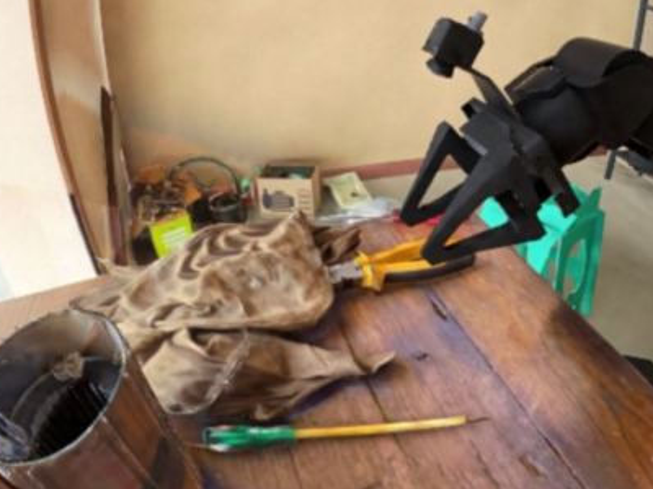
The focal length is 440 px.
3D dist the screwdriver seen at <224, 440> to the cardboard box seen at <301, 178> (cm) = 189.5
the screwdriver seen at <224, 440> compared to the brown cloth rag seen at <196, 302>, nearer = screwdriver
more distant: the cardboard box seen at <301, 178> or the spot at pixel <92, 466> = cardboard box seen at <301, 178>
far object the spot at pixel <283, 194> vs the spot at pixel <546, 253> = spot at pixel <283, 194>
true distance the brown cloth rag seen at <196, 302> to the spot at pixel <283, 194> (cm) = 179.6
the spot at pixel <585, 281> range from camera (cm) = 136.4
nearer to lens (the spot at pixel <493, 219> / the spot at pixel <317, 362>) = spot at pixel <317, 362>
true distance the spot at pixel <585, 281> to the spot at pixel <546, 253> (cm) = 31.5
